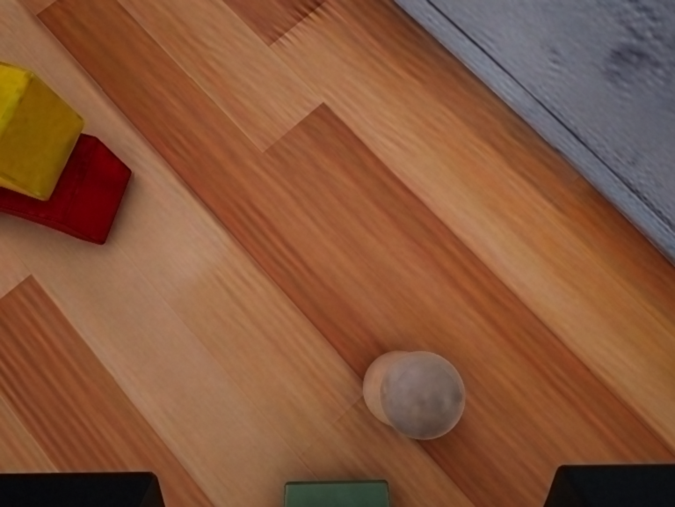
<question>Straight-line distance, the red arch block at [96, 188] to the surface at [399, 295] in cm? Format: JSON</question>
<answer>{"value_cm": 10.7}</answer>
<question>Straight-line distance, the plain wooden toy at [390, 383] to the surface at [92, 110] in cm? Format: JSON</question>
<answer>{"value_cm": 15.5}</answer>
<question>Straight-line distance, the surface at [127, 301] to the surface at [285, 23] in cm? Format: JSON</question>
<answer>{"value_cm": 12.1}</answer>
<question>Straight-line distance, the surface at [177, 244] to the surface at [512, 265] in cm? Format: JSON</question>
<answer>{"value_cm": 11.9}</answer>
<question>Estimate the distance between the camera and the plain wooden toy at [390, 383]. (in cm) Format: JSON</question>
<answer>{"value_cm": 12.2}</answer>
